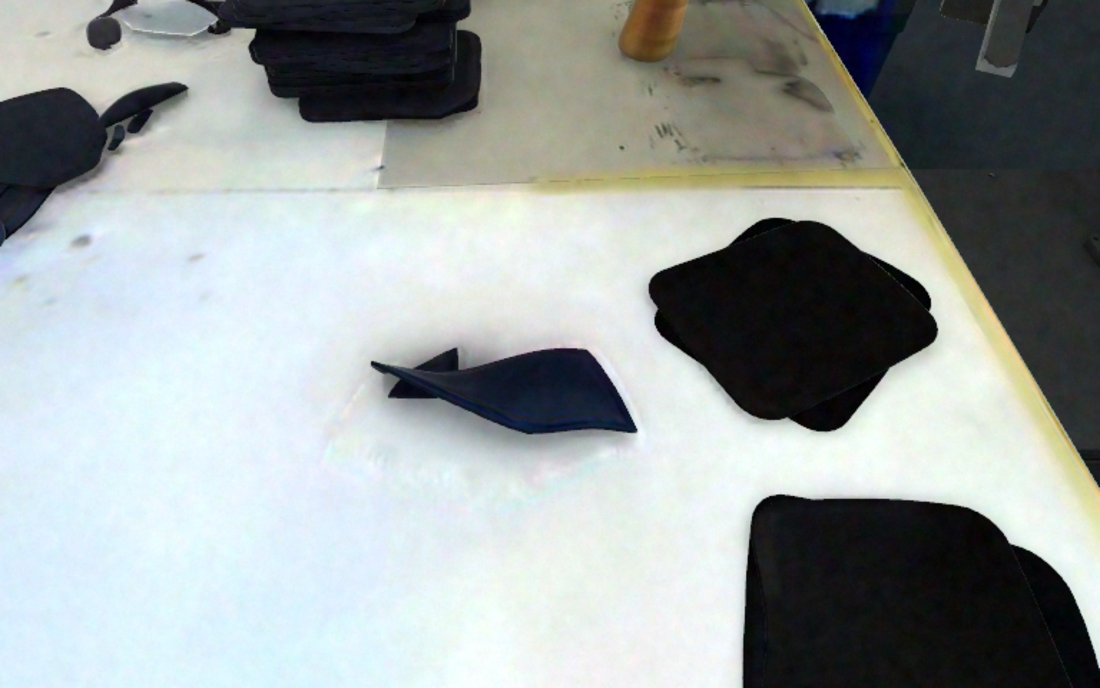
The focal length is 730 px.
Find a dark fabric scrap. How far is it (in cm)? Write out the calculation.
Location: (544, 406)
Opposite edges: (392, 389), (618, 392)
Span in pixels = √((618 - 392)² + (392 - 389)²) = 226 px
Actual span ≈ 11.1 cm
Distance from the camera = focal length × actual span / span in pixels = 730 × 11.1 / 226 = 35.9 cm
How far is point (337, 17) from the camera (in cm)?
47.0
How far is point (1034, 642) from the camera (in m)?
0.288
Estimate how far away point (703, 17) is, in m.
0.624
